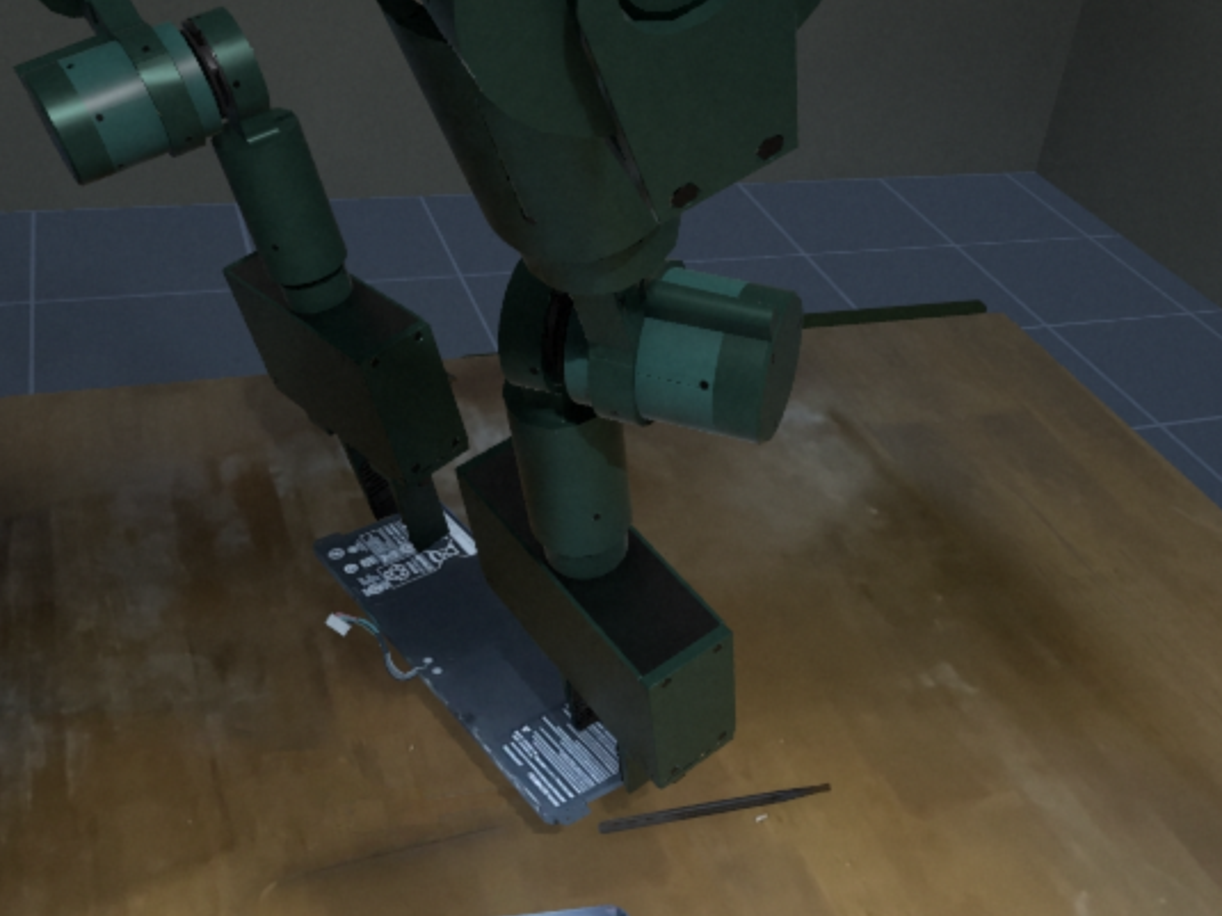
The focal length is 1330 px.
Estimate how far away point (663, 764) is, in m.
0.578
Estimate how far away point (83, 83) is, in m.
0.588
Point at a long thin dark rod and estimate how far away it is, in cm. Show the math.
Location: (812, 789)
Endpoints: (598, 828), (830, 786)
Size in the image = sqrt((830 - 598)**2 + (828 - 786)**2) = 236 px
Real size ~ 14.3 cm
Distance = focal length * real size / size in the image = 1330 * 14.3 / 236 = 80.6 cm
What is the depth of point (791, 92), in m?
0.203
